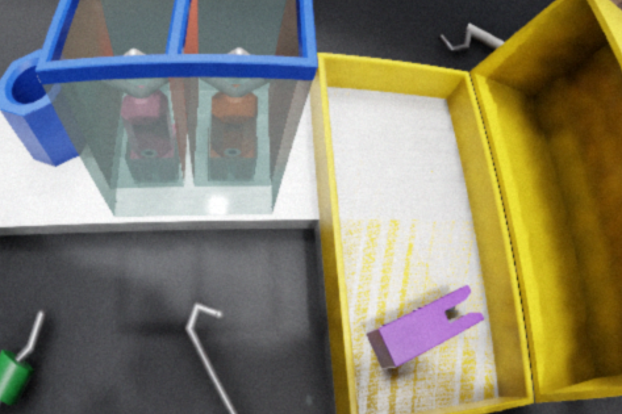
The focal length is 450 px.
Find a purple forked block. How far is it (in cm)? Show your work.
Pixel: (404, 334)
Opposite edges: (416, 309), (434, 346)
Size in the image = √((434 - 416)² + (346 - 309)²) = 41 px
Actual size ≈ 1.5 cm
Distance = focal length × actual size / size in the image = 450 × 1.5 / 41 = 16.5 cm
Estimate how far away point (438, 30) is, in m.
0.241
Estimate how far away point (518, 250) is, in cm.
16.6
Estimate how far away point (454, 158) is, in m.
0.199
